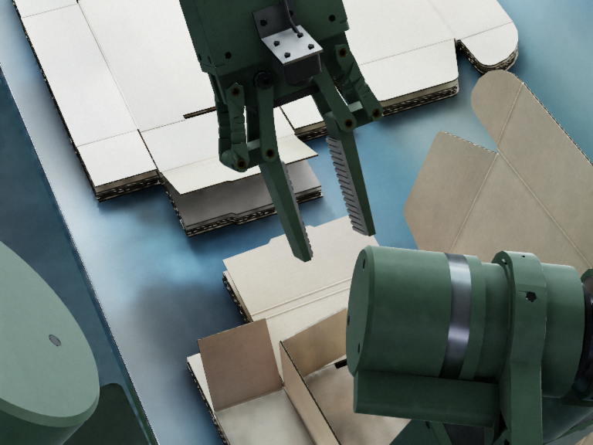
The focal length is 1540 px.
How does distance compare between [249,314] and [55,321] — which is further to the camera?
[249,314]

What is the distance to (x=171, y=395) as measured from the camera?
3.480ft

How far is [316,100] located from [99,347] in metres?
1.096

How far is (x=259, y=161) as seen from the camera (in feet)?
3.228

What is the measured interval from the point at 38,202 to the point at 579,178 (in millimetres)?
1438

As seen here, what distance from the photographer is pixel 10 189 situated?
2251 millimetres

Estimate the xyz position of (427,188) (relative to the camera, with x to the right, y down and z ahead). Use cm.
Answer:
(8.7, -2.2, 102.5)

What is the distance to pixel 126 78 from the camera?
49.71 inches

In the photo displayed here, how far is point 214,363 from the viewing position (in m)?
1.027

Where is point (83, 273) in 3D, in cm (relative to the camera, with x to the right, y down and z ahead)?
(-16.0, 3.8, 115.5)

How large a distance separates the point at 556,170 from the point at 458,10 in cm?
42.1

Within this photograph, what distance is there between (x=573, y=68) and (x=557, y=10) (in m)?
0.075

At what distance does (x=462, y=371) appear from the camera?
62.1cm

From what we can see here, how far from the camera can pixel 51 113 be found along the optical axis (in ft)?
4.126

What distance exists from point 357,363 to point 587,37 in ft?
2.460

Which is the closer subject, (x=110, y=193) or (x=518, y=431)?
(x=518, y=431)

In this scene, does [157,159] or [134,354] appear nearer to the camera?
[134,354]

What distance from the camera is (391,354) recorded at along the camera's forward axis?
61.4 centimetres

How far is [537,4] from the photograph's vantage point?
52.61 inches

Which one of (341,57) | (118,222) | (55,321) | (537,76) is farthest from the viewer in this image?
(537,76)

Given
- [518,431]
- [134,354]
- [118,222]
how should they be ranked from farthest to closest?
1. [118,222]
2. [134,354]
3. [518,431]

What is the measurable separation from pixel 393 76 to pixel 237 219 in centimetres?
19.3

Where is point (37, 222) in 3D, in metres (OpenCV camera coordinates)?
(-0.370, 0.001, 2.204)
